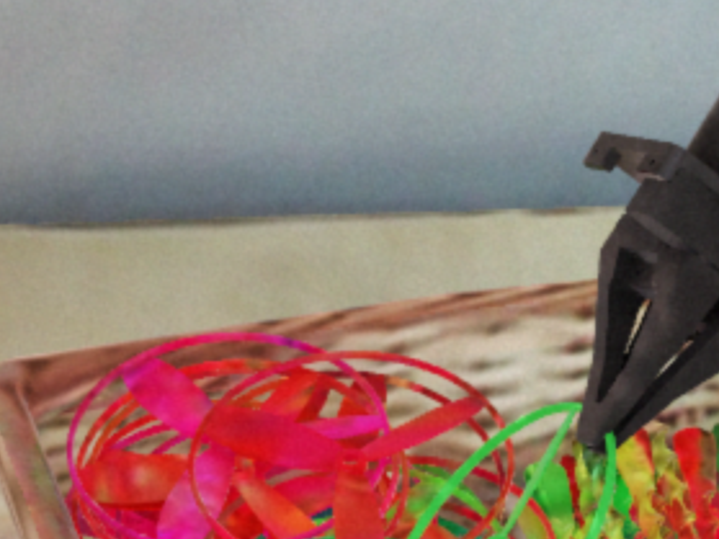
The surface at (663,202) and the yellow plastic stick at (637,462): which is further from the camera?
yellow plastic stick at (637,462)
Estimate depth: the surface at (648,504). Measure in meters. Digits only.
2.27
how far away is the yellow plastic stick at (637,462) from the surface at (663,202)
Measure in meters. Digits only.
0.32
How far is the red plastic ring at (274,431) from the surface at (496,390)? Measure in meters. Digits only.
0.16
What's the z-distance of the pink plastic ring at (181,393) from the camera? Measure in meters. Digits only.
2.22
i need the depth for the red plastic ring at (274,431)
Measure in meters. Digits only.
2.19
